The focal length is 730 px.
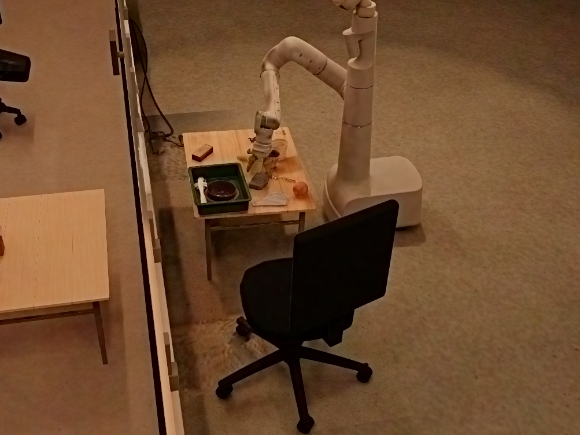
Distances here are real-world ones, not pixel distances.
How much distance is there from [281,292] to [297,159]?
107.8cm

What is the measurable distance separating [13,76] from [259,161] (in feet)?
5.91

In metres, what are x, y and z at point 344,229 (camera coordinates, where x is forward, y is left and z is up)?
(2.505, -0.185, -0.040)

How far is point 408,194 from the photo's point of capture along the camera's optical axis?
156.95 inches

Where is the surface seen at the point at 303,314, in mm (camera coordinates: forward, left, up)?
(2633, -48, -347)

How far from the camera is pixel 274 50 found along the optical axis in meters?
3.67

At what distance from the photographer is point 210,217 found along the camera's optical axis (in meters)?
3.48

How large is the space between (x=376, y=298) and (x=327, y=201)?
4.470ft

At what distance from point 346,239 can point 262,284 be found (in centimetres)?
63.8

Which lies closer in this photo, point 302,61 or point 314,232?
point 314,232

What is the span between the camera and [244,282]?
3067 millimetres

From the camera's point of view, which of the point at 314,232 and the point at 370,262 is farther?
the point at 370,262

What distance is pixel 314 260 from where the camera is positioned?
2504 millimetres

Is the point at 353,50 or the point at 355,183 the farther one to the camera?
the point at 355,183

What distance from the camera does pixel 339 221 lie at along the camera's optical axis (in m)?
2.50

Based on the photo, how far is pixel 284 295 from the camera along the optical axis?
3.01 metres

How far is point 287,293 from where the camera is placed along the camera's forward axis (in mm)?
3024
